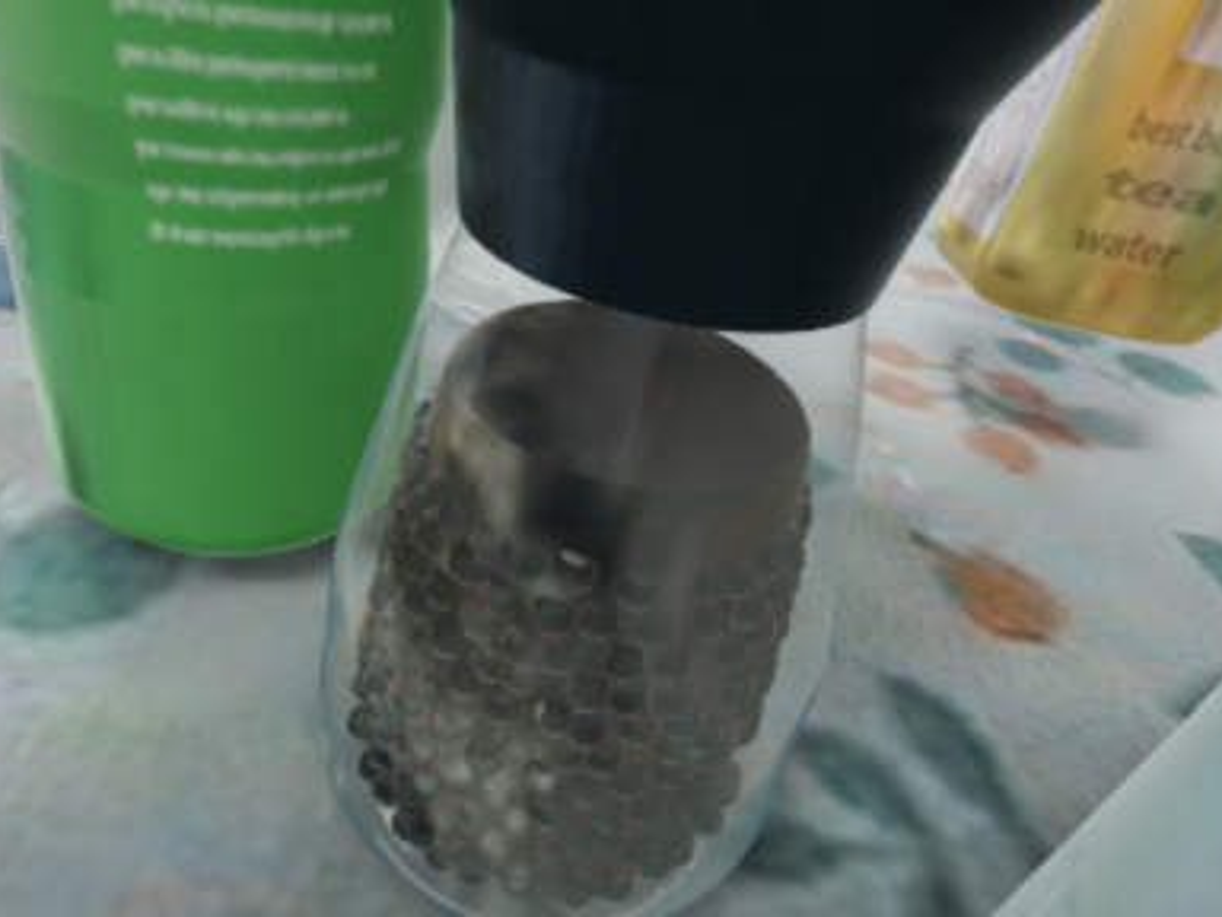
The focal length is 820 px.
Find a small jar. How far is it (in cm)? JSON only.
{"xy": [580, 657], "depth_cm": 6.7}
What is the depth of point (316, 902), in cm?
9.4
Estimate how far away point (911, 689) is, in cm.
13.5
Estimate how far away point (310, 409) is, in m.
0.12
